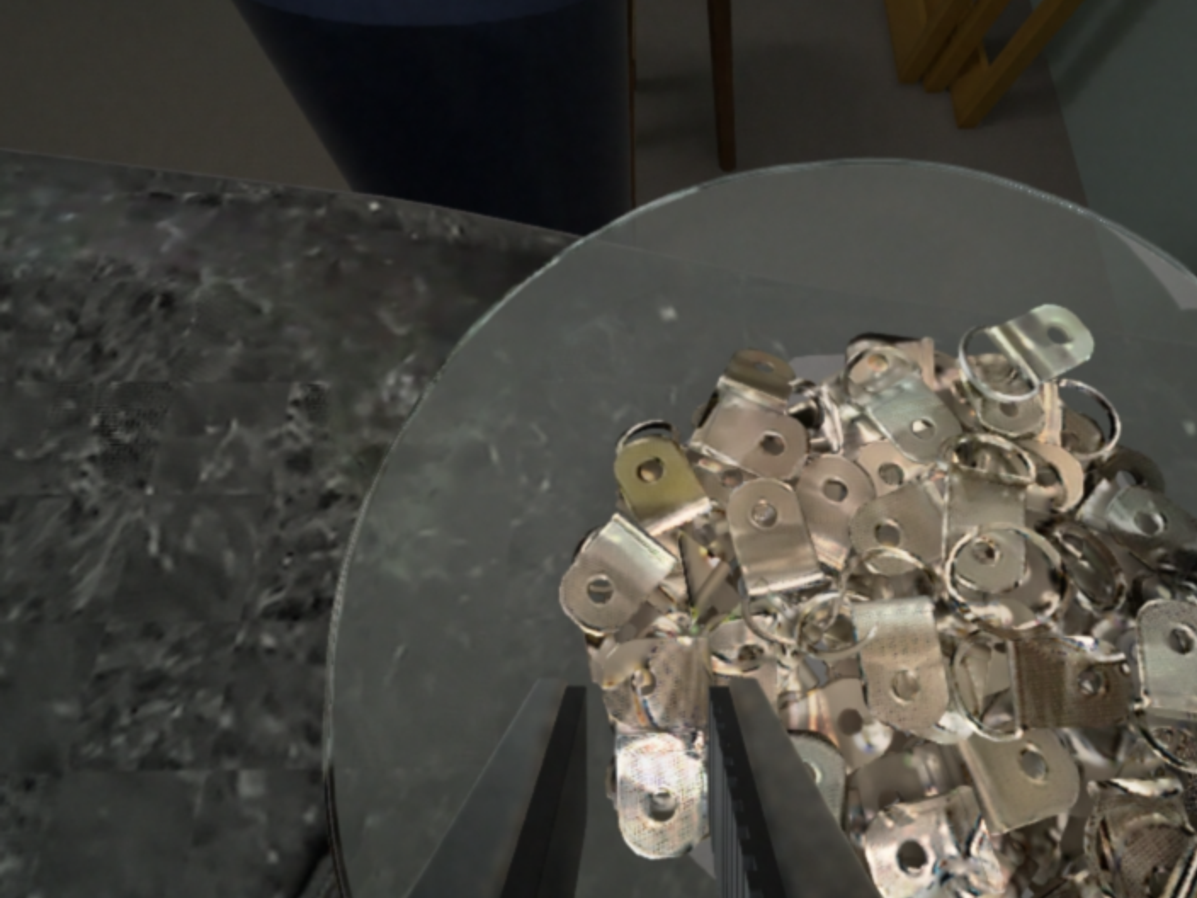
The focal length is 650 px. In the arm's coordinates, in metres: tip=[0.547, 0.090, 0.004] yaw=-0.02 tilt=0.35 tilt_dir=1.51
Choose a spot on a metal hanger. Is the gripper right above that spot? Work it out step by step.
Metal hanger: at (663, 755)
Where the gripper would land: (646, 746)
Error right in the image ≈ 0.002 m
Error up in the image ≈ -0.002 m
Image right, in the arm's axes = (cos(yaw), sin(yaw)) = (cos(-0.02), sin(-0.02)) = (1.000, -0.020)
Image up, in the arm's axes = (-sin(yaw), cos(yaw)) = (0.020, 1.000)
Move = error right · image right + error up · image up = 0.002 · (1.000, -0.020) + (-0.002) · (0.020, 1.000) = (0.002, -0.002) m
New position = tip + move = (0.547, 0.090) + (0.002, -0.002) = (0.549, 0.088) m
Length of the move = √(0.002² + (-0.002)²) = 0.003 m
Lined up (within 0.02 m)? 0.003 < 0.02, so yes
